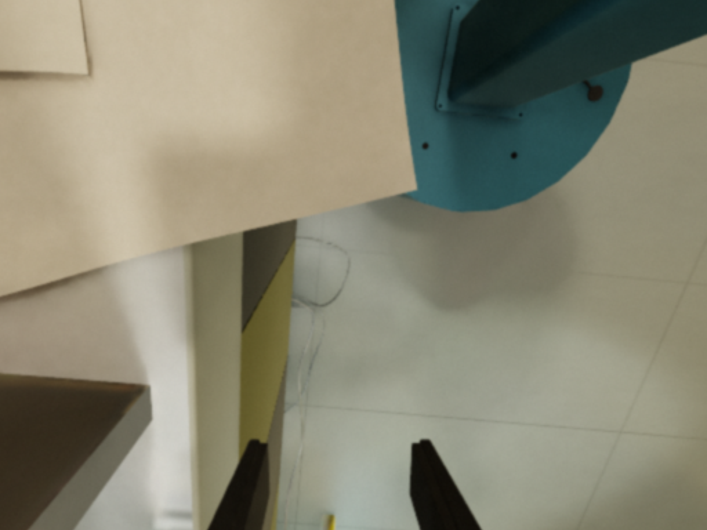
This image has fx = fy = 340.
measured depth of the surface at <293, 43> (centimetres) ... 12.1
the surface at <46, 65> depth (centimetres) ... 11.1
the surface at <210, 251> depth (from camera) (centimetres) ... 16.3
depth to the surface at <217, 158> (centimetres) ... 12.7
